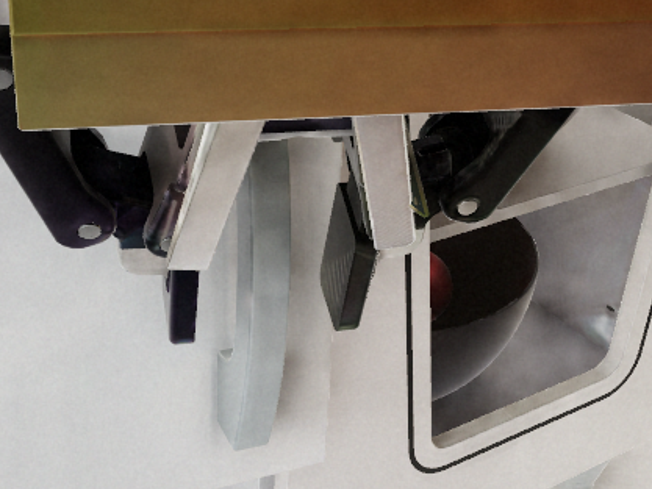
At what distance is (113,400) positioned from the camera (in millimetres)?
354

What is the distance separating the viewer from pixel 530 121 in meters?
0.269

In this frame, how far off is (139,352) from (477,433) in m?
0.204

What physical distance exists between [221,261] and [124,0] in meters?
0.228

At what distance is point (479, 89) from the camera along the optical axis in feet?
0.458

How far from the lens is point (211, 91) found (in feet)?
0.429

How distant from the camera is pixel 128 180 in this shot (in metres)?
0.275

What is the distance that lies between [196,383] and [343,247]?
0.083 m

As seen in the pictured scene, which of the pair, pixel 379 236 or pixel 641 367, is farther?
pixel 641 367

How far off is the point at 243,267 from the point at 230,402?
52 mm

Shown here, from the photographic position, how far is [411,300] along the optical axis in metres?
0.448

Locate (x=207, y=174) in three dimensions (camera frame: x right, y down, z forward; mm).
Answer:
(-25, -15, 251)

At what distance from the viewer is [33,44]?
118mm

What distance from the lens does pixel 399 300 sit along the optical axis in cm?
44.4

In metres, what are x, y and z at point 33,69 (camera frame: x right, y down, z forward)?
(-0.029, -0.018, 0.122)

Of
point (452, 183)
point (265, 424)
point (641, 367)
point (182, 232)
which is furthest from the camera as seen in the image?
point (641, 367)

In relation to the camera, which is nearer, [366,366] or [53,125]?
[53,125]

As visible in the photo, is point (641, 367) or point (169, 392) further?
point (641, 367)

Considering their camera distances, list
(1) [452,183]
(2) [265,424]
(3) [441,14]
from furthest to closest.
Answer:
(2) [265,424]
(1) [452,183]
(3) [441,14]

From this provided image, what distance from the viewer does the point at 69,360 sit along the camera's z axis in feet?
1.121

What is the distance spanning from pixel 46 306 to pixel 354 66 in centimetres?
21.8

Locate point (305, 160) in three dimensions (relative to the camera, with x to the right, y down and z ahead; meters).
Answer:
(-0.006, -0.024, 0.342)

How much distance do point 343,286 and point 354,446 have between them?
170 mm
